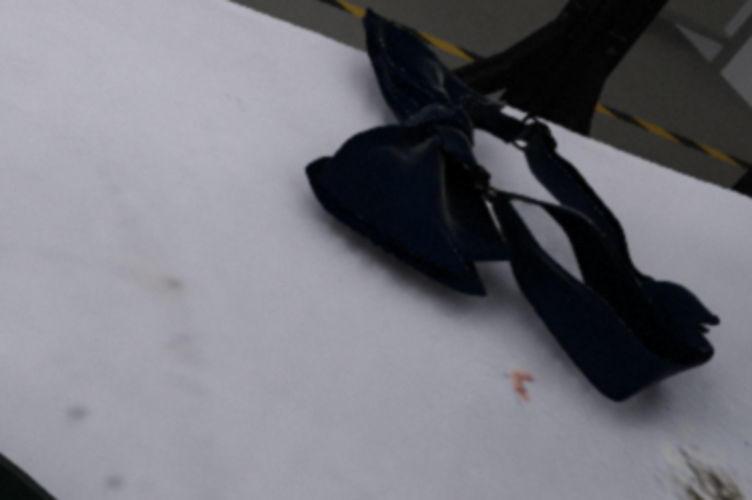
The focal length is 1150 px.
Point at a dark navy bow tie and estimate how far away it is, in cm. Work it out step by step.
Pixel: (439, 175)
Edges: (374, 126), (713, 352)
Size in pixels = sqrt((713 - 374)**2 + (352 - 126)**2) = 407 px
Physical size ~ 10.4 cm
Distance = focal length * physical size / size in pixels = 1150 * 10.4 / 407 = 29.4 cm
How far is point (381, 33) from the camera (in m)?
0.35
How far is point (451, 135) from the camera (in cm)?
30.7
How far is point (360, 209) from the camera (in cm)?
27.3
